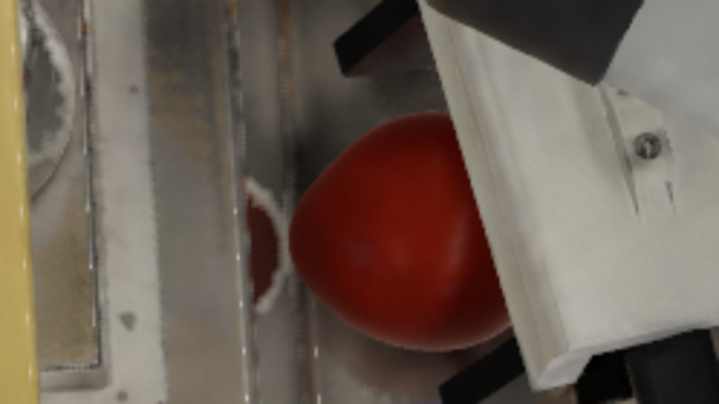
I'm trying to figure out if the point at [700, 186] or the point at [408, 318] is closer to the camera. Which? Tell me briefly.
Answer:
The point at [700, 186] is closer to the camera.
What's the camera's distance to the point at [500, 108]? Tell me briefly.
Answer:
I'd say 85.4cm.
What's the range from the camera to the point at [93, 385]? Tell me briefly.
Answer:
101.2cm or so.
Check which of the point at [495, 171] and the point at [64, 24] is farther from the camera. Tell me briefly.
Answer:
That's the point at [64, 24].
